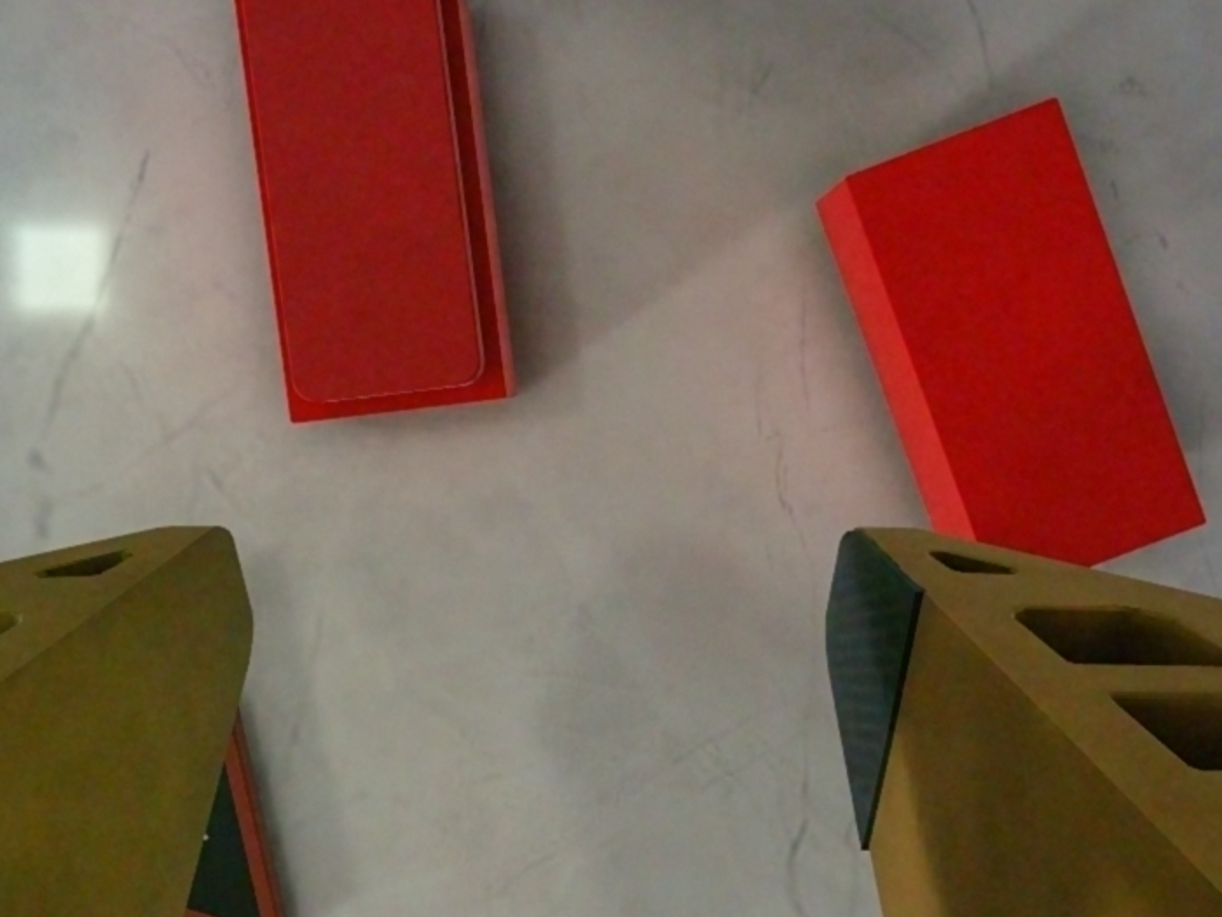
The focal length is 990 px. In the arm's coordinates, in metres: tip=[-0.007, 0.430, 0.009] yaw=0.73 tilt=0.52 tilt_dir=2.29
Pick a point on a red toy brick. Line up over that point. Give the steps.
Red toy brick: at (1046, 432)
Going straight down, the gripper lands at: (562, 496)
Offset right in the picture ≈ 0.069 m
Offset up in the picture ≈ 0.012 m
Picture right, in the arm's axes = (cos(yaw), sin(yaw)) = (cos(0.73), sin(0.73)) = (0.745, 0.667)
Picture up, in the arm's axes = (-sin(yaw), cos(yaw)) = (-0.667, 0.745)
Move = offset right × picture right + offset up × picture up = 0.069 × (0.745, 0.667) + 0.012 × (-0.667, 0.745) = (0.043, 0.055) m
Target = tip + move = (-0.007, 0.430) + (0.043, 0.055) = (0.036, 0.485) m
Length of the move = √(0.043² + 0.055²) = 0.070 m
Already lined up (within 0.02 m)? 0.070 ≥ 0.02, so no
